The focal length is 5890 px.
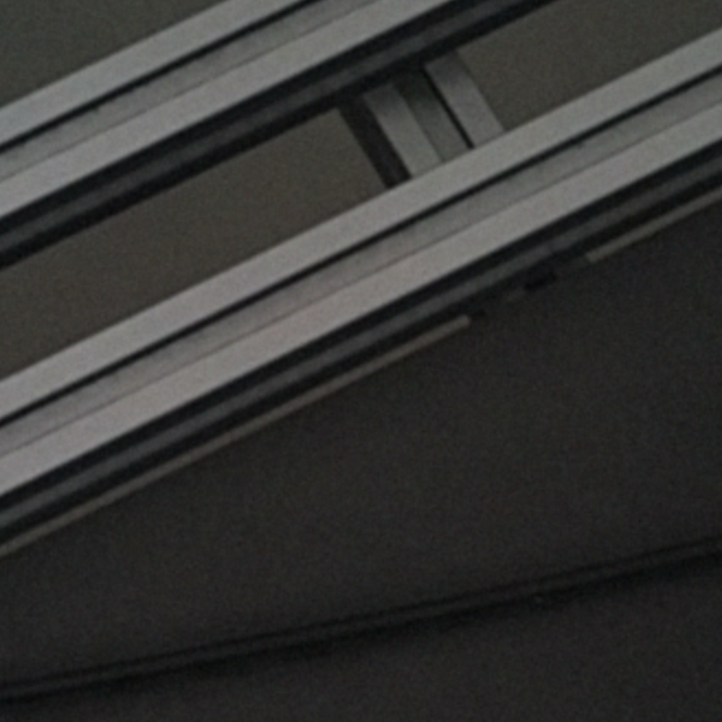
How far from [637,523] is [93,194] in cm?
17.4

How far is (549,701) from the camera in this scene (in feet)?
5.028

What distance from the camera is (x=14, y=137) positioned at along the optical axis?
1578 mm

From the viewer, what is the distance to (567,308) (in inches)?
62.29

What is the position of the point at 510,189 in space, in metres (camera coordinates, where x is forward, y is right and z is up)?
(1.576, 0.040, 0.046)

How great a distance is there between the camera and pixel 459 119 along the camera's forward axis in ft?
5.296

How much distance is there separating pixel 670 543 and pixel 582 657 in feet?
0.132

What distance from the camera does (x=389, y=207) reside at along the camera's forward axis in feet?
5.146

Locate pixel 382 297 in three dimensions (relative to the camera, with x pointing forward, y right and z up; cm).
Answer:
(155.7, 0.6, 1.7)

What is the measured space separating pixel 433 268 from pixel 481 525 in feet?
0.227

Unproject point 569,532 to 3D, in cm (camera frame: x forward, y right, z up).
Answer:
(155.4, 5.5, -4.5)

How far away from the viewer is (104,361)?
5.080ft

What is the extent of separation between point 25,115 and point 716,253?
0.622 feet

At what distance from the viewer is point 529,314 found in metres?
1.581

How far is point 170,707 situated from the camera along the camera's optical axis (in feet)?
5.025

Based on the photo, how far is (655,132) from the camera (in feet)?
5.197
